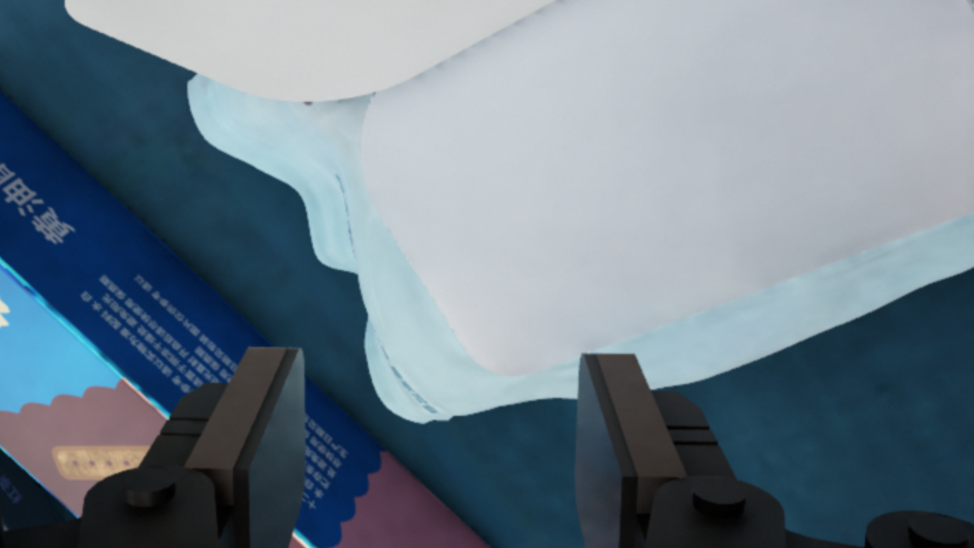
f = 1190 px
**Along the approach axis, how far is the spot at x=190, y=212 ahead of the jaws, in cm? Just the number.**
18.5

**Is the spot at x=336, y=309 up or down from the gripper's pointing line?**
down

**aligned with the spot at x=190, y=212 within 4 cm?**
No

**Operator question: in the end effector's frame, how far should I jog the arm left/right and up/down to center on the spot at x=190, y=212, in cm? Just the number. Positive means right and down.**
(-7.5, 1.9)

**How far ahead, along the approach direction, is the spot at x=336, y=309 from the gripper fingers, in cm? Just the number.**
17.9

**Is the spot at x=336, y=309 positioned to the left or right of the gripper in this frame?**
left

